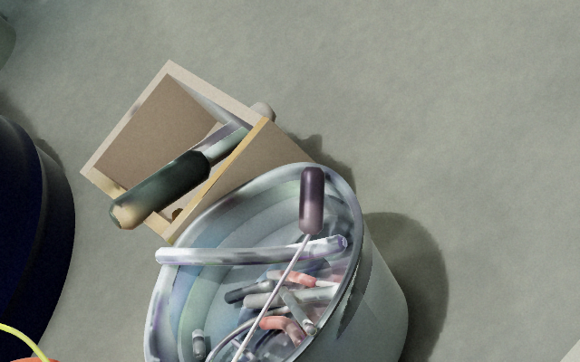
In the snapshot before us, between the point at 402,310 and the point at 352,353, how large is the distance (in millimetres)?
113

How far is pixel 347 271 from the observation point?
88.31 inches

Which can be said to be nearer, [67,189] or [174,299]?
[174,299]

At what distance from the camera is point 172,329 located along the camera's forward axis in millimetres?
2436

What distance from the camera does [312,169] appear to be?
7.696 ft

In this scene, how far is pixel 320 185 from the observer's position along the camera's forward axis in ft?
7.694

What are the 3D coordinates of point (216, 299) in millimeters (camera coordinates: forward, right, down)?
(2478, -86, 138)

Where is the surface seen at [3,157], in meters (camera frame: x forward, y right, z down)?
(2.877, -0.387, -0.031)

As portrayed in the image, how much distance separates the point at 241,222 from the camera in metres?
2.479

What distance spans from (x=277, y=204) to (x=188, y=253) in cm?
11.9

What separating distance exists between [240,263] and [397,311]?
0.614 feet

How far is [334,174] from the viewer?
2.357m

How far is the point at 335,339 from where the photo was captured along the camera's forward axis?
226.5 cm

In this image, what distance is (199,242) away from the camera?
2.475 m

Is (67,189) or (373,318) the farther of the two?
(67,189)

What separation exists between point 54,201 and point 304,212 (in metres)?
0.677

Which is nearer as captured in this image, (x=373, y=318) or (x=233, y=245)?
(x=373, y=318)
